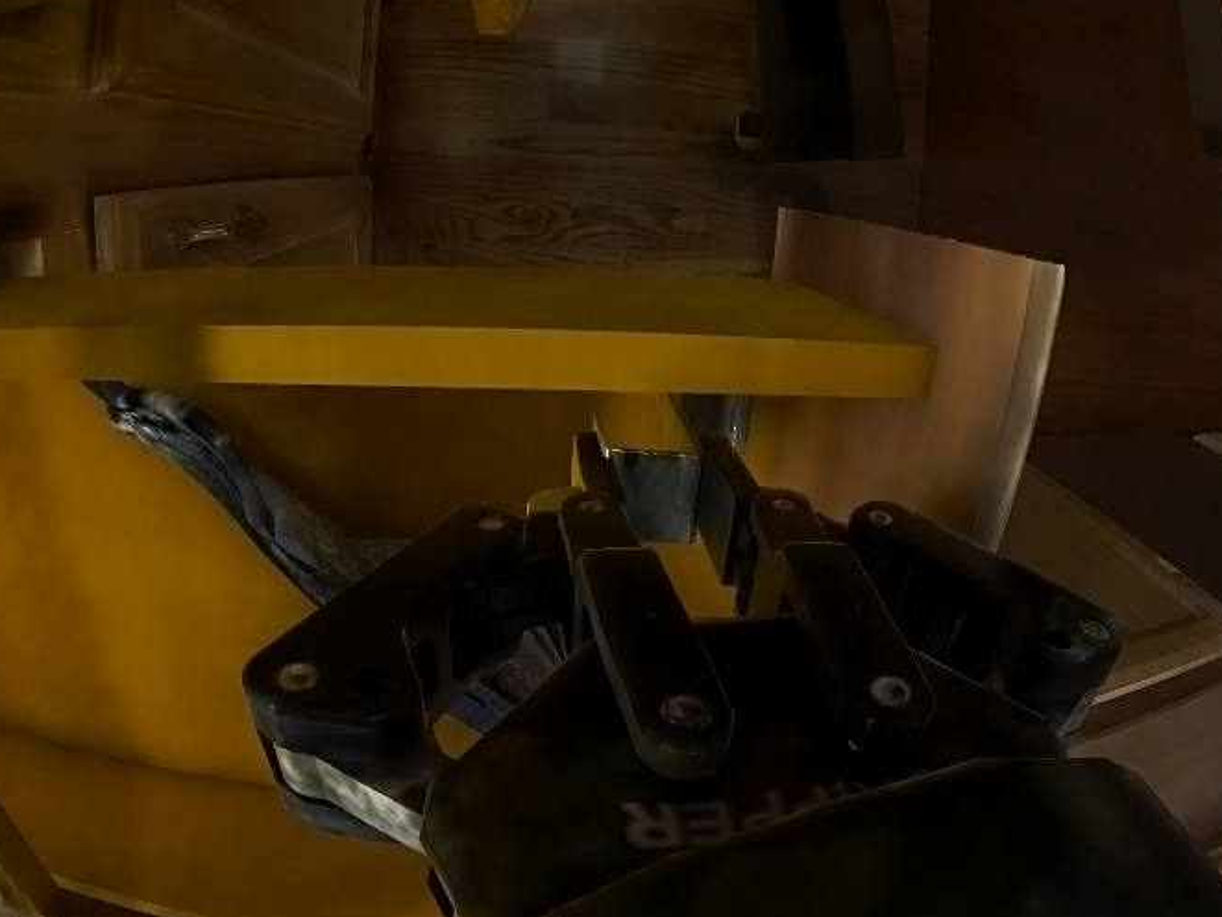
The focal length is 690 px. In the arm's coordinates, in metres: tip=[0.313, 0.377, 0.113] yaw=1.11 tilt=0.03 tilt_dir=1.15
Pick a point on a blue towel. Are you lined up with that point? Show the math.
Blue towel: at (287, 518)
Spot straight below the gripper: (611, 386)
Offset right in the image ≈ -0.097 m
Offset up in the image ≈ -0.020 m
Image right, in the arm's axes = (cos(yaw), sin(yaw)) = (cos(1.11), sin(1.11)) = (0.445, 0.896)
Image up, in the arm's axes = (-sin(yaw), cos(yaw)) = (-0.896, 0.445)
Move = offset right · image right + offset up · image up = -0.097 · (0.445, 0.896) + (-0.020) · (-0.896, 0.445) = (-0.025, -0.096) m
Goal = tip + move = (0.313, 0.377) + (-0.025, -0.096) = (0.288, 0.281) m
Length of the move = √((-0.025)² + (-0.096)²) = 0.099 m
Lined up (within 0.02 m)? 0.099 ≥ 0.02, so no
